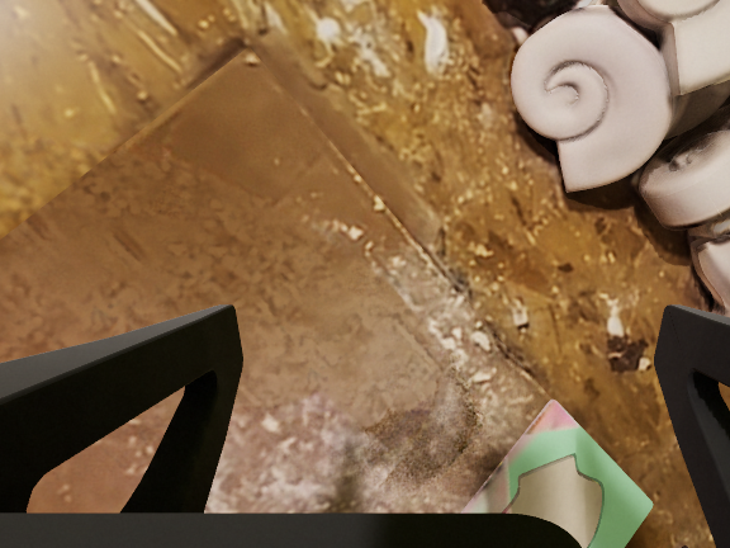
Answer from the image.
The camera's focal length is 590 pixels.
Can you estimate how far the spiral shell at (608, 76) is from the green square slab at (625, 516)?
Approx. 7.9 in.
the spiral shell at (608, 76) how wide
Approx. 2.4 in.
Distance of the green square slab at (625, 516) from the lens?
Approx. 11.0 in.
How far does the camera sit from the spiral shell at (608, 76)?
Approx. 9.5 in.
